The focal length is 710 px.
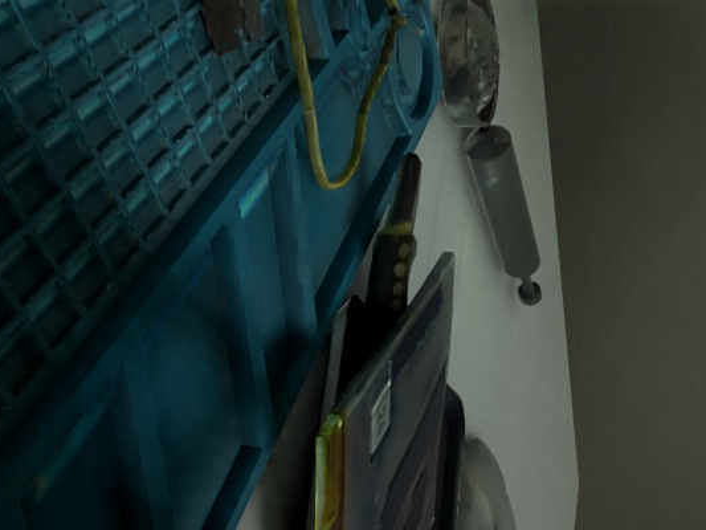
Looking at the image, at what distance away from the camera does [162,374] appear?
0.112 meters

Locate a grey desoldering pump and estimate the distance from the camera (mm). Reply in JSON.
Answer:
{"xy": [502, 174], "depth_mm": 293}

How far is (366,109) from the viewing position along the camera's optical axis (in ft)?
0.601

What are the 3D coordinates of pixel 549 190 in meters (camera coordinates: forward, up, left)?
(0.521, 0.055, -0.143)

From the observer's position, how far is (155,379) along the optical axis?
110 millimetres

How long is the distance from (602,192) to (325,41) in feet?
1.607

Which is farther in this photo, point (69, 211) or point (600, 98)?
point (600, 98)

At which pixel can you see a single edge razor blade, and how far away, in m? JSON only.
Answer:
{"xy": [224, 20], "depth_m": 0.126}

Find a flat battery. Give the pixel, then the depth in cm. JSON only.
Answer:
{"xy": [371, 459], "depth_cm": 14.8}

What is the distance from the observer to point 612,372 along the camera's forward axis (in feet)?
2.324

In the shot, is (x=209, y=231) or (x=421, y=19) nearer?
(x=209, y=231)

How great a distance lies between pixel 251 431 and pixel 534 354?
36.2 centimetres

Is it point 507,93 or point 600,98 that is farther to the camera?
point 600,98

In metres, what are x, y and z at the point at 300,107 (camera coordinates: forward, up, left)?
(0.144, 0.032, 0.011)

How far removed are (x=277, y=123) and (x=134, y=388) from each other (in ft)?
0.199

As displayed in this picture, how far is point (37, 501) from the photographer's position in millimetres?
89

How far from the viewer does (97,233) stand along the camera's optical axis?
3.87 inches

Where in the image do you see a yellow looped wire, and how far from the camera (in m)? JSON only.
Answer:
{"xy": [354, 163], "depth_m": 0.177}

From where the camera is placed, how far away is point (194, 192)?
119mm

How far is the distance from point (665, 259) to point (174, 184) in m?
0.579

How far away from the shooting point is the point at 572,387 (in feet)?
2.418
